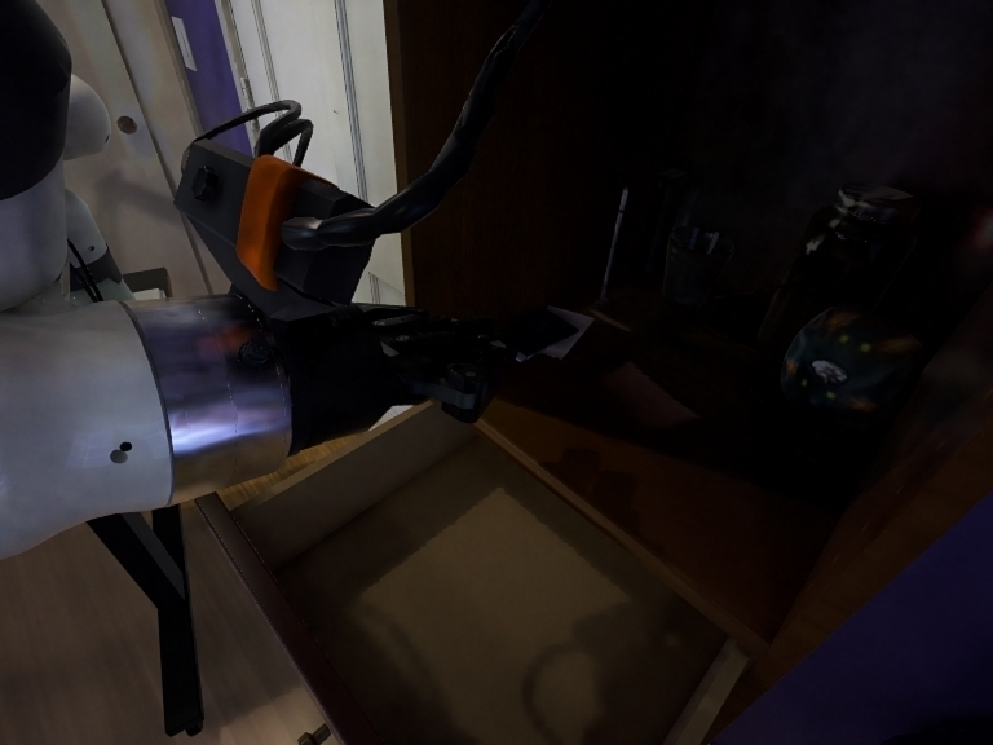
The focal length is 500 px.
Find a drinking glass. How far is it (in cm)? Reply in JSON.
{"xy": [692, 270], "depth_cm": 55.5}
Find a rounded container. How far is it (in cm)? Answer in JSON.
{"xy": [861, 349], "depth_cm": 39.3}
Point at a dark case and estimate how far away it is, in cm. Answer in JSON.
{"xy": [648, 245], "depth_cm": 62.1}
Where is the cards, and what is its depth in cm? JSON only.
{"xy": [564, 326], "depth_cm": 54.2}
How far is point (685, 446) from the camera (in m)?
0.421
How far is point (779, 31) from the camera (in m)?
0.483
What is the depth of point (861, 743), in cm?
81.1
